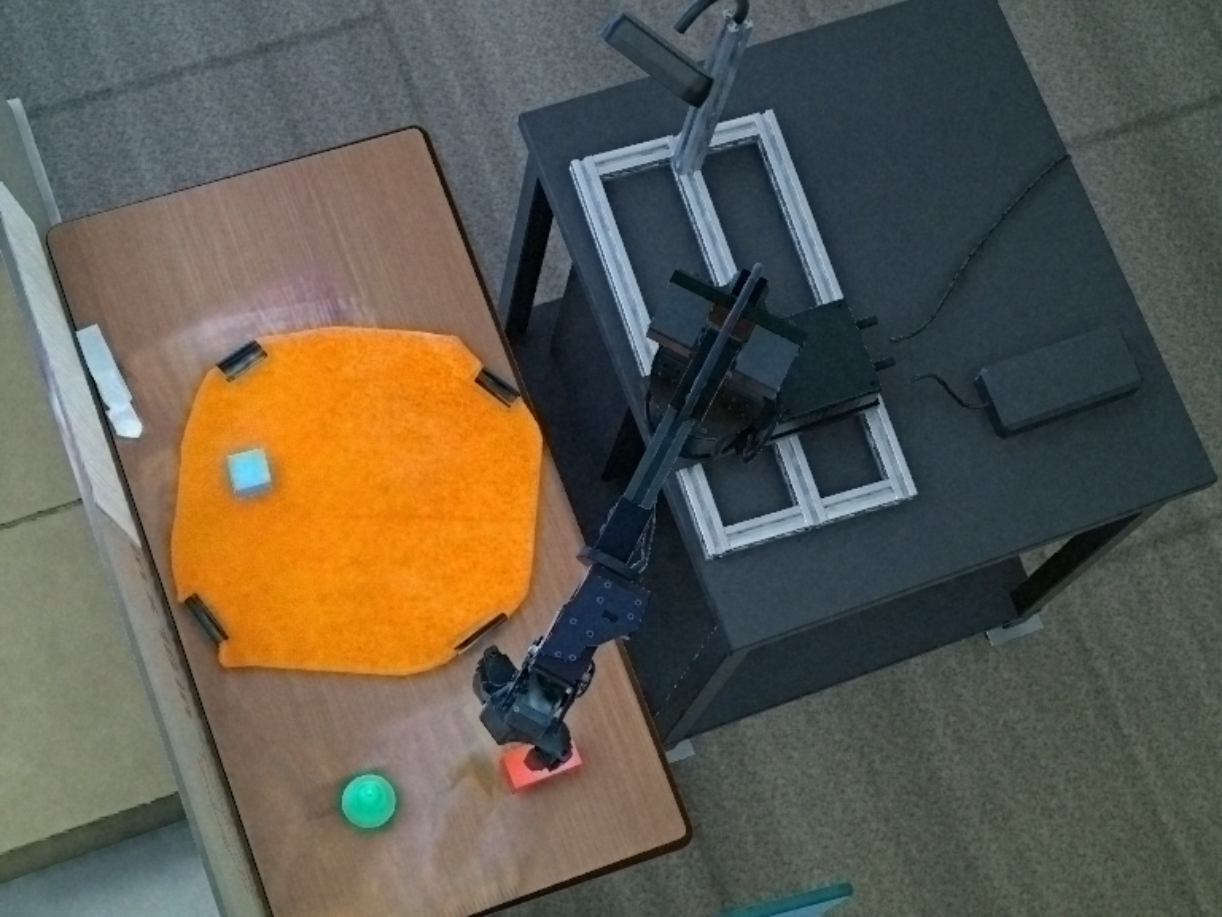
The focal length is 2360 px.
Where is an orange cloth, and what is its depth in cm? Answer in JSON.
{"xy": [315, 554], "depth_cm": 193.5}
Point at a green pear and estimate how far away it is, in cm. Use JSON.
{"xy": [371, 806], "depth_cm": 183.4}
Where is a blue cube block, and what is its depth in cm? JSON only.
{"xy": [252, 470], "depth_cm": 192.3}
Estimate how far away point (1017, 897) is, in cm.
262.8
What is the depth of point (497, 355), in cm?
200.9
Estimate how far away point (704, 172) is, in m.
2.14
